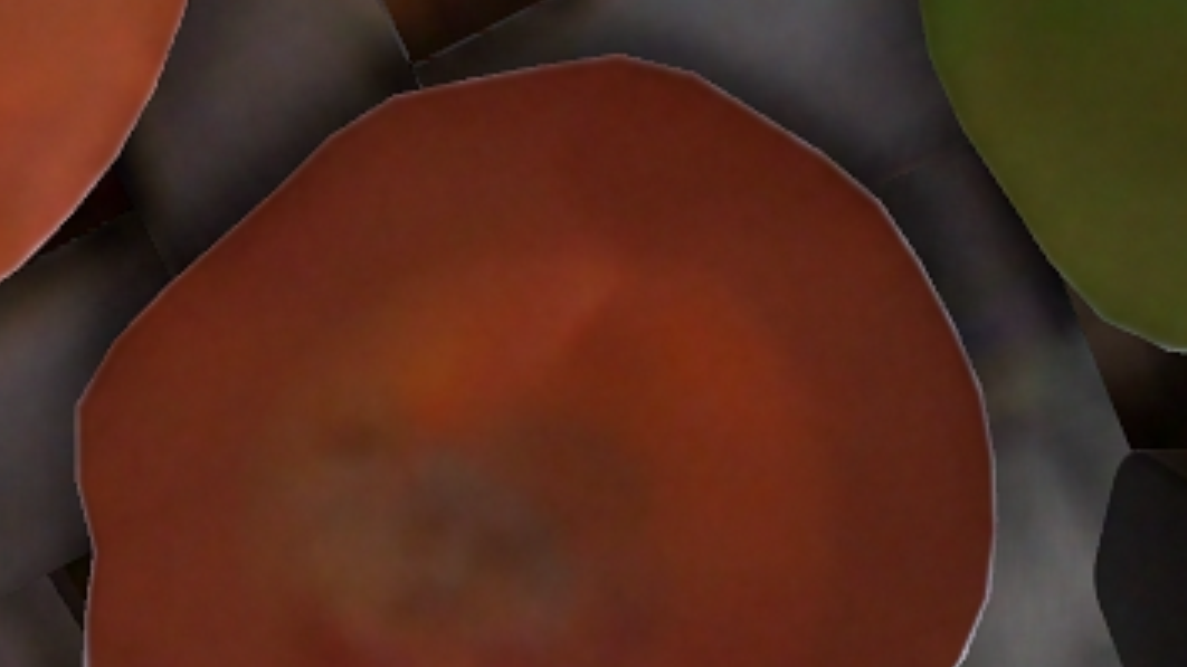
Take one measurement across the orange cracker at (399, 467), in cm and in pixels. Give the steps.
True size: about 5.9 cm
Endpoints: (77, 467), (995, 467)
Size in the image = 995 - 77 = 918 px
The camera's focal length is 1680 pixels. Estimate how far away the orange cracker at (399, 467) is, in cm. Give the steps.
Distance from the camera = focal length * true size / size in the image = 1680 * 5.9 / 918 = 10.8 cm
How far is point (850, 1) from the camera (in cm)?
10.5
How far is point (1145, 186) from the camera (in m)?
0.10
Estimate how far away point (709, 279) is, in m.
0.11
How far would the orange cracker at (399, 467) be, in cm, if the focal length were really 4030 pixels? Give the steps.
Distance from the camera = focal length * true size / size in the image = 4030 * 5.9 / 918 = 25.9 cm
